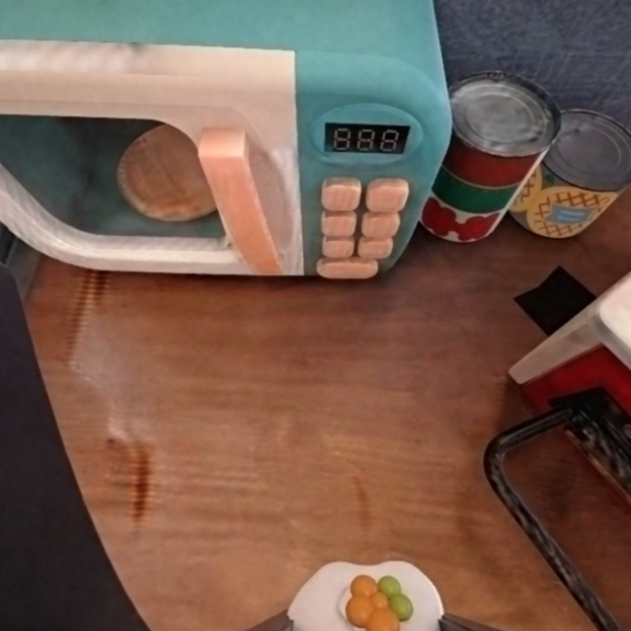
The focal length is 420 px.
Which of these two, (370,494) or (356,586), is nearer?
(356,586)

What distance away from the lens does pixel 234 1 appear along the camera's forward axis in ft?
0.47

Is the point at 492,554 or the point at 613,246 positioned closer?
the point at 492,554

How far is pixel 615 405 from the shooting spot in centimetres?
17.8

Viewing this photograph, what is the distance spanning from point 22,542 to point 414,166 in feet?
0.58

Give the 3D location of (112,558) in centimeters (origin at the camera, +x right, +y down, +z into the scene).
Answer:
(-10.0, 12.0, 21.5)

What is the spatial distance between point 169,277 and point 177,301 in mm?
19

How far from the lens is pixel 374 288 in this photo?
267 millimetres

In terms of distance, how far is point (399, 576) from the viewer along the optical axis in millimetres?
91

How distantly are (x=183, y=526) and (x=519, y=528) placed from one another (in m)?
0.17

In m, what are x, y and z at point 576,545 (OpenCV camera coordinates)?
(0.133, 0.116, 0.211)

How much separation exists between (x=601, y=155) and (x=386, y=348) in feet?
0.57

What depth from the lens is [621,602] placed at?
20.1 centimetres

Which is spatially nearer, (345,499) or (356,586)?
(356,586)

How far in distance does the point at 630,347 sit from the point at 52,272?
1.032 ft

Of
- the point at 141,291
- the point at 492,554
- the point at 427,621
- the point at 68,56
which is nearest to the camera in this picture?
the point at 427,621

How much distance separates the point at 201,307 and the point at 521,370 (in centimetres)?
19.2

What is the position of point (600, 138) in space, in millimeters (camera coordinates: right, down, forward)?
(174, -109, 245)

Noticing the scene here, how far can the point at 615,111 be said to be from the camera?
265mm

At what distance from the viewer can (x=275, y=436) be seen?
0.23m

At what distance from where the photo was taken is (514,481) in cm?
22.2

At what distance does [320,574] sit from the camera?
93 millimetres

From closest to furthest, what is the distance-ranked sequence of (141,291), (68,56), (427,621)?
1. (427,621)
2. (68,56)
3. (141,291)
